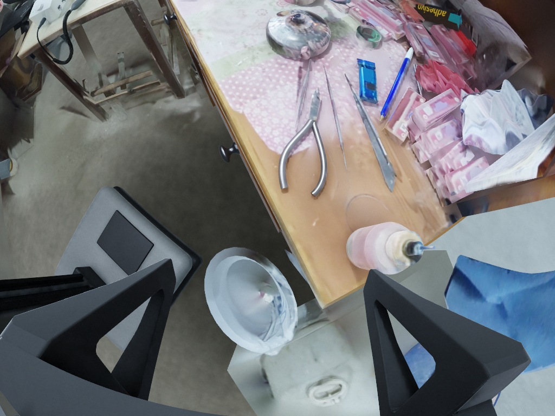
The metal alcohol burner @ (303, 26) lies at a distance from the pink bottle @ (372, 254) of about 28.6 cm.
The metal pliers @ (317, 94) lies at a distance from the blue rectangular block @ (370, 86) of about 7.1 cm.
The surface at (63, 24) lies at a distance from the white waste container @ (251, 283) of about 103.4 cm.
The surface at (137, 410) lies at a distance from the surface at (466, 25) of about 47.6 cm.
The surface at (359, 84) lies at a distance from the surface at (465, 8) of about 21.9 cm.
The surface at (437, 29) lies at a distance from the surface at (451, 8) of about 5.1 cm.
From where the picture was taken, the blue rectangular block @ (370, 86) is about 29.6 cm away.
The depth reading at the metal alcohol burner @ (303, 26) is 28.4 cm.
